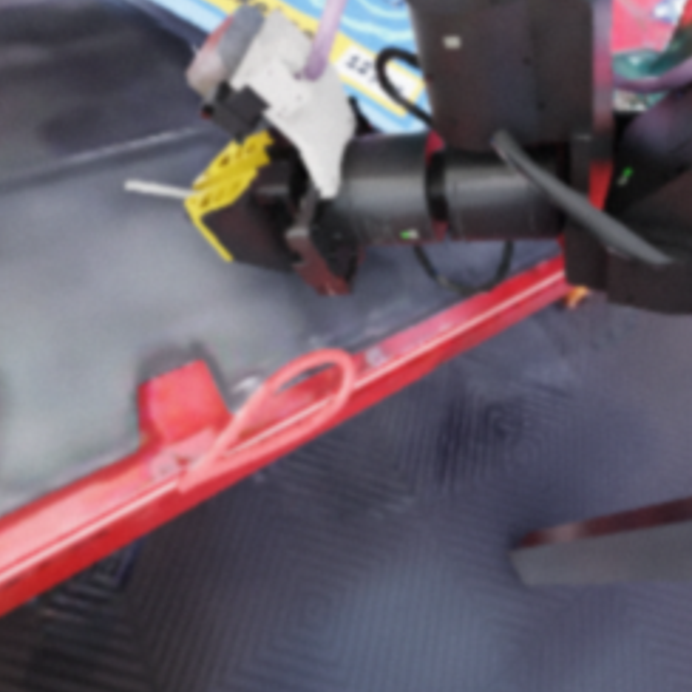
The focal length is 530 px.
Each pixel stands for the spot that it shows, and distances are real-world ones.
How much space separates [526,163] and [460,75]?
39mm

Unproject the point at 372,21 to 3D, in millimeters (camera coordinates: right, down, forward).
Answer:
(23, -288, 409)

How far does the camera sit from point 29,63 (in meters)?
0.351

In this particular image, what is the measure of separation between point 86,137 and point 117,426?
18.7cm

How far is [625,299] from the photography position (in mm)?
199

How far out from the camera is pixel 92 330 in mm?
299

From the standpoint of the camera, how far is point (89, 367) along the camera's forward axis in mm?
293

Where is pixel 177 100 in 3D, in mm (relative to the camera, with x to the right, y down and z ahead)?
(-119, -178, 357)

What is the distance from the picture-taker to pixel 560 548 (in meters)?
0.644

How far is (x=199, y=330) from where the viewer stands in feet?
1.004

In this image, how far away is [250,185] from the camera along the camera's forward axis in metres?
0.250

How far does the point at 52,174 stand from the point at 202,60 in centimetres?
17.5

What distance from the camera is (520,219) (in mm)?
220

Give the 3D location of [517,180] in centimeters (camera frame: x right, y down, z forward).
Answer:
(7.3, -7.2, 21.0)

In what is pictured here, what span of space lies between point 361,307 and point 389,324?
20mm

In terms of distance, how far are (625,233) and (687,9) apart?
0.294 m

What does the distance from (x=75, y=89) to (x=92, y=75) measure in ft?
0.056

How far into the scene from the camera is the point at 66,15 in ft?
1.215
